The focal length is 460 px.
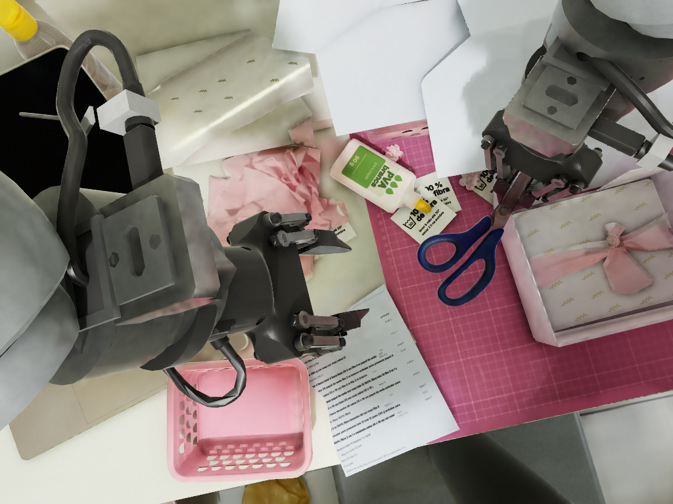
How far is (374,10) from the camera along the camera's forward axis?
0.523 metres

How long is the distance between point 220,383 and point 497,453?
0.447 m

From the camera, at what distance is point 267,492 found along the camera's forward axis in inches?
46.31

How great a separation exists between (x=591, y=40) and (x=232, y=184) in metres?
0.462

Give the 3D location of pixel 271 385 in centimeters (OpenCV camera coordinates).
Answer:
(-8.0, 16.6, 57.0)

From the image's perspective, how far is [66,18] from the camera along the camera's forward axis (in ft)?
1.696

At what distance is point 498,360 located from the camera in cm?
56.2

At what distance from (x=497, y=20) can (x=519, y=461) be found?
2.013ft

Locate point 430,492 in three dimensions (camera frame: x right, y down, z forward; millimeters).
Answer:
(206, 525, 1002)

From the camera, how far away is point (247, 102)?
21.17 inches

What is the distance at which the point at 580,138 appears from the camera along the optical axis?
23.3 centimetres

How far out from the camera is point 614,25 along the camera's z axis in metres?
0.231

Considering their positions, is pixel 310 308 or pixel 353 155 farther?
pixel 353 155

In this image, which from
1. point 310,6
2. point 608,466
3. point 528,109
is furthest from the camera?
point 608,466

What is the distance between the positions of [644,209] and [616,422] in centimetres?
93.7

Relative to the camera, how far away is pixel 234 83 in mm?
546

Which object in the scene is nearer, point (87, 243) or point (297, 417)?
point (87, 243)
